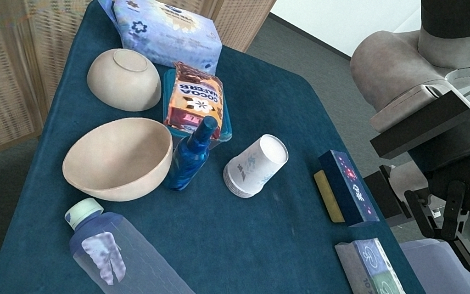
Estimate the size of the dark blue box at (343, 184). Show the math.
True span ~ 16.5 cm
Opposite edges: (327, 151), (364, 226)
Span in pixels = sqrt((364 - 327)**2 + (226 - 151)**2) = 84 px
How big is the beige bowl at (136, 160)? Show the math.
True span ~ 12.1 cm
Opposite edges: (64, 159), (171, 159)
Span in pixels = 171 - 64 = 107 px
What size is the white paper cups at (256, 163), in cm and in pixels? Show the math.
True span ~ 11.8 cm
Opposite edges: (230, 190), (280, 140)
Span in pixels = sqrt((280 - 230)**2 + (190 - 140)**2) = 71 px
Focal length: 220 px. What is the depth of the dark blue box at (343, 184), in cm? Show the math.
Depth = focal length * true span / span in pixels = 220 * 16.5 / 84 = 43.2 cm
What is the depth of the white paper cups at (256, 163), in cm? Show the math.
Depth = focal length * true span / span in pixels = 220 * 11.8 / 71 = 36.6 cm
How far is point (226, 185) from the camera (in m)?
0.376
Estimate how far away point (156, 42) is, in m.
0.423
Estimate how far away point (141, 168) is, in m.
0.303
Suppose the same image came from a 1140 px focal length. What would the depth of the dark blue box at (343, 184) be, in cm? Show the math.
Depth = focal length * true span / span in pixels = 1140 * 16.5 / 84 = 223.9 cm
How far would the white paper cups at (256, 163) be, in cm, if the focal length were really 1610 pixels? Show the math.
Depth = focal length * true span / span in pixels = 1610 * 11.8 / 71 = 267.6 cm
